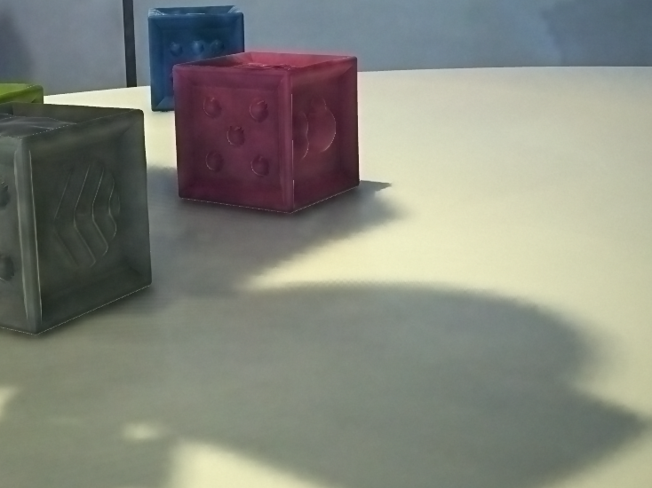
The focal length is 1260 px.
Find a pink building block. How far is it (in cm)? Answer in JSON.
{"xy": [251, 156], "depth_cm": 47.7}
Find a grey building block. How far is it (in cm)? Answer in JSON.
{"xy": [54, 230], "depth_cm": 34.9}
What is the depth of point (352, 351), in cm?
32.3
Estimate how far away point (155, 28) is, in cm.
70.2
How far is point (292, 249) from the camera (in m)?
0.420
